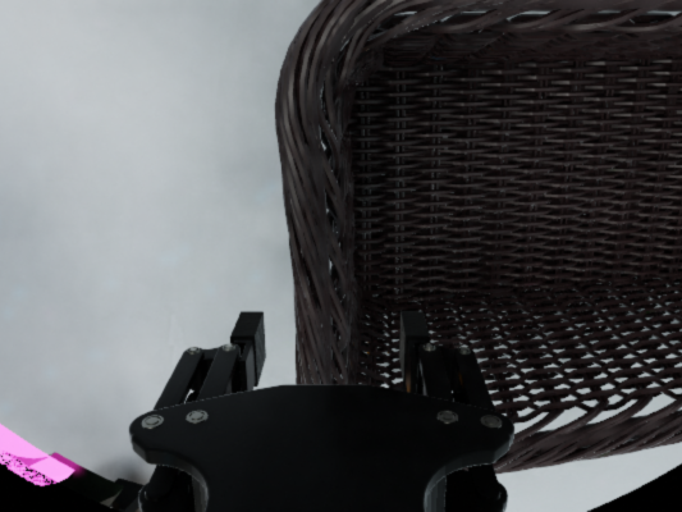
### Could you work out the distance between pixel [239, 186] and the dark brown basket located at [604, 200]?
19.7cm

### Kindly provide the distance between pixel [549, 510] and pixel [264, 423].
roughly 33.0cm

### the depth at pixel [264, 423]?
It's about 14.3cm away.

